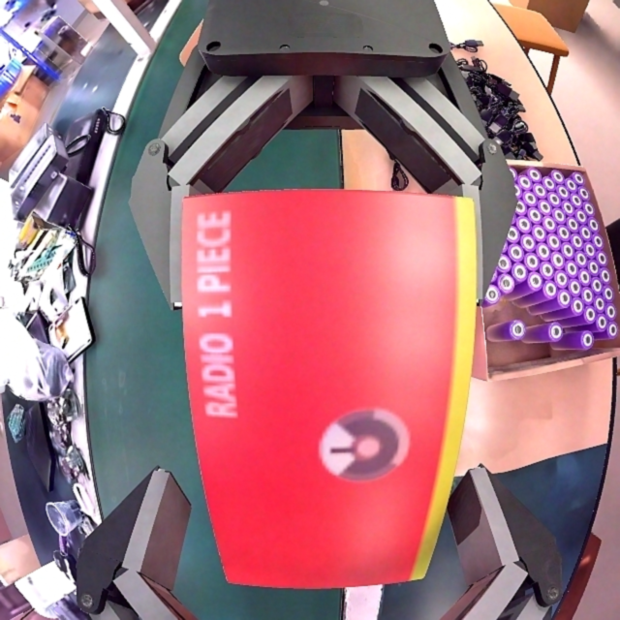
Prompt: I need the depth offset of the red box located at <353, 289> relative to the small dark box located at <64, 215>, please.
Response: -34 centimetres.

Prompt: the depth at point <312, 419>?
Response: 8 centimetres.

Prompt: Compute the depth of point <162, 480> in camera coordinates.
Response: 8 centimetres.

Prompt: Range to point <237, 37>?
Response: 7 centimetres.

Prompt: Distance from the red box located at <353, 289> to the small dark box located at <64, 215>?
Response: 58 centimetres.

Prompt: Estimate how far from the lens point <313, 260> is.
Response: 8 centimetres.

